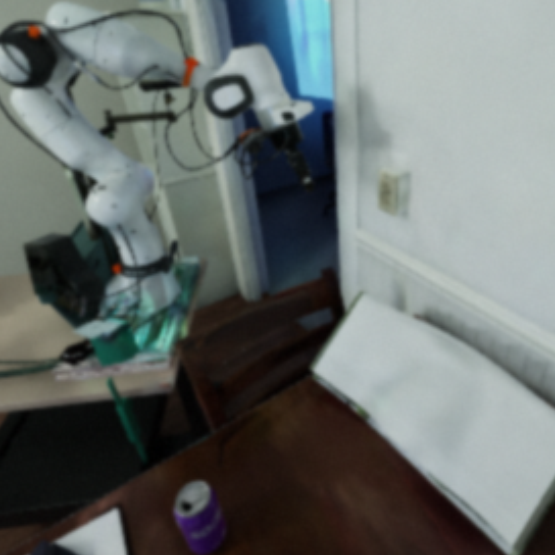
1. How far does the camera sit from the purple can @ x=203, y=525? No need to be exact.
68 cm.
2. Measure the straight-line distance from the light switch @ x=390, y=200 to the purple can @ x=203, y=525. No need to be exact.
80 cm.
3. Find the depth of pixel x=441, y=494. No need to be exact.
73 cm.
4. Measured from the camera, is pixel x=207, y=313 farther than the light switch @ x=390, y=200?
Yes.
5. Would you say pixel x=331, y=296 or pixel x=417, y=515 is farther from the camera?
Pixel x=331, y=296.
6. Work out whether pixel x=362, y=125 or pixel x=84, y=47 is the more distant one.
Pixel x=362, y=125.
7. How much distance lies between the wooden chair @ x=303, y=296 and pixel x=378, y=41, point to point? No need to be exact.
66 cm.
